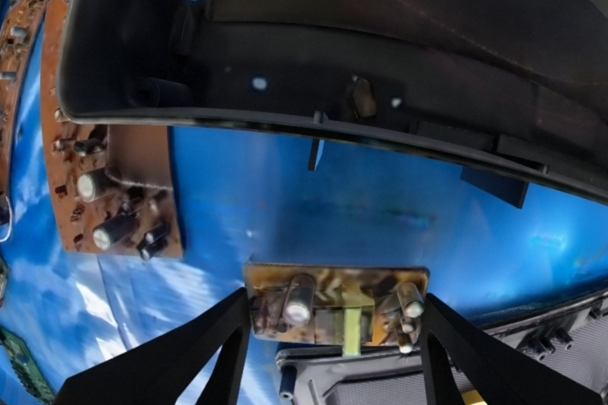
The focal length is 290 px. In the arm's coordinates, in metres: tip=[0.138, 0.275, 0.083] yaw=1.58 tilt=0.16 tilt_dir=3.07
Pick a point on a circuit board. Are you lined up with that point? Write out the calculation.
Circuit board: at (1, 267)
Going straight down, the gripper lands at: (335, 281)
Error right in the picture ≈ -0.275 m
Error up in the picture ≈ -0.021 m (measured parallel to the ground, though from here the point appears above the landing spot)
Picture right, in the arm's axes = (cos(yaw), sin(yaw)) = (cos(1.58), sin(1.58)) = (-0.009, 1.000)
Picture up, in the arm's axes = (-sin(yaw), cos(yaw)) = (-1.000, -0.009)
Move = error right * picture right + error up * picture up = -0.275 * (-0.009, 1.000) + (-0.021) * (-1.000, -0.009) = (0.023, -0.275) m
Target = tip + move = (0.138, 0.275) + (0.023, -0.275) = (0.161, 0.000) m
Length of the move = sqrt(0.023^2 + (-0.275)^2) = 0.276 m
Lined up (within 0.02 m)? 0.276 >= 0.02, so no
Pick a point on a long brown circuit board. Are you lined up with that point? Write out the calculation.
Long brown circuit board: at (2, 172)
Going straight down, the gripper lands at: (335, 281)
Error right in the picture ≈ -0.223 m
Error up in the picture ≈ 0.056 m
Picture right, in the arm's axes = (cos(yaw), sin(yaw)) = (cos(1.58), sin(1.58)) = (-0.009, 1.000)
Picture up, in the arm's axes = (-sin(yaw), cos(yaw)) = (-1.000, -0.009)
Move = error right * picture right + error up * picture up = -0.223 * (-0.009, 1.000) + 0.056 * (-1.000, -0.009) = (-0.054, -0.224) m
Target = tip + move = (0.138, 0.275) + (-0.054, -0.224) = (0.084, 0.051) m
Length of the move = sqrt((-0.054)^2 + (-0.224)^2) = 0.230 m
Lined up (within 0.02 m)? 0.230 >= 0.02, so no
